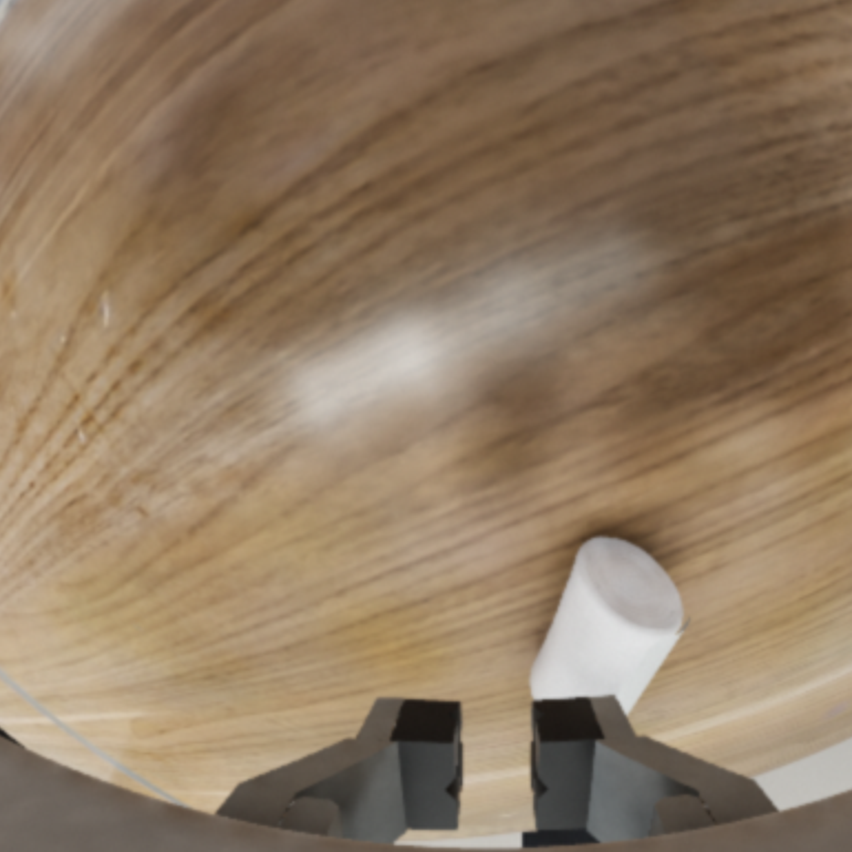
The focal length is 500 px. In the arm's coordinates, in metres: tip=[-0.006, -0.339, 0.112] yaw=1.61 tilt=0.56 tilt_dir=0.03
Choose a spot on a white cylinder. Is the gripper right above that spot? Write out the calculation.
White cylinder: pixel (583, 645)
Where the gripper would land: (495, 533)
Gap right in the picture ≈ 0.021 m
Gap up in the picture ≈ -0.015 m
Picture right, in the arm's axes = (cos(yaw), sin(yaw)) = (cos(1.61), sin(1.61)) = (-0.039, 0.999)
Picture up, in the arm's axes = (-sin(yaw), cos(yaw)) = (-0.999, -0.039)
Move = gap right × picture right + gap up × picture up = 0.021 × (-0.039, 0.999) + (-0.015) × (-0.999, -0.039) = (0.014, 0.022) m
Goal = tip + move = (-0.006, -0.339) + (0.014, 0.022) = (0.008, -0.317) m
Length of the move = √(0.014² + 0.022²) = 0.026 m
Lined up (within 0.02 m)? 0.026 ≥ 0.02, so no
